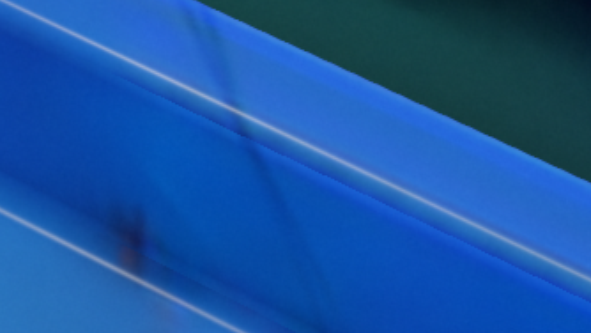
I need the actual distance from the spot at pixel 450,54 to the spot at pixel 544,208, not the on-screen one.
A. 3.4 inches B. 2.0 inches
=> B
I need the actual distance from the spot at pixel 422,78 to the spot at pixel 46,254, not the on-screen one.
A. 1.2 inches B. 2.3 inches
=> B
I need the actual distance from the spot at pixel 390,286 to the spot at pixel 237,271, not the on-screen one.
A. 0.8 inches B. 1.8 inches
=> A
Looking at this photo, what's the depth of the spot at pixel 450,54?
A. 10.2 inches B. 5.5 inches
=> A
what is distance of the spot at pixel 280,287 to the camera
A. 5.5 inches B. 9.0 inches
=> B
